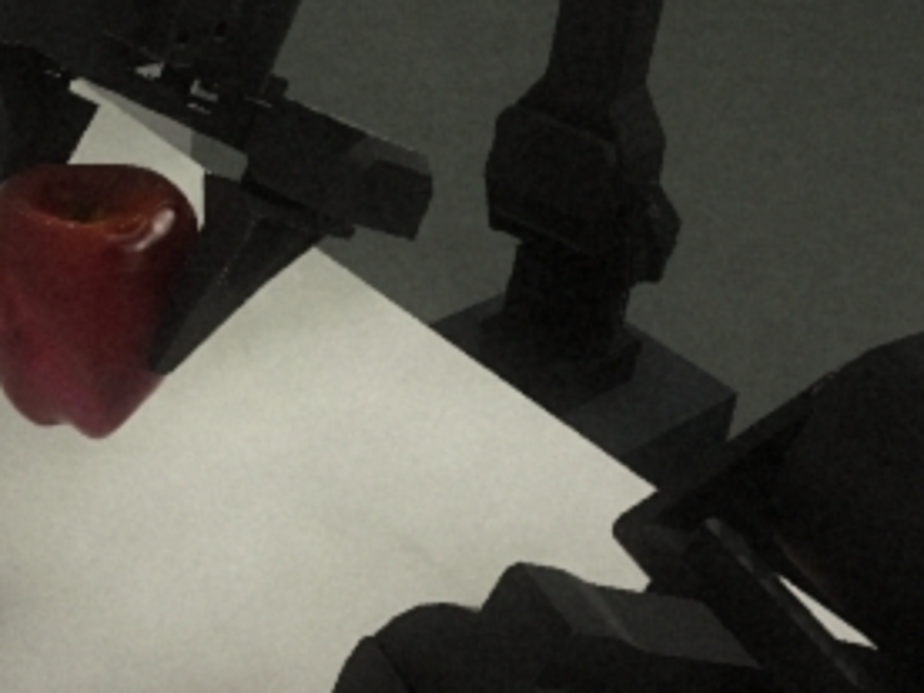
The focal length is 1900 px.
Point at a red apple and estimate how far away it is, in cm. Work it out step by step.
Location: (95, 232)
Opposite edges: (42, 424), (102, 164)
Size in the image = √((102 − 42)² + (424 − 164)²) = 267 px
Actual size ≈ 9.0 cm
Distance = focal length × actual size ÷ size in the image = 1900 × 9.0 ÷ 267 = 64.0 cm
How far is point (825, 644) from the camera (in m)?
0.351
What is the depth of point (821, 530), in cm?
37.2
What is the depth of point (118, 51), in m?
0.572
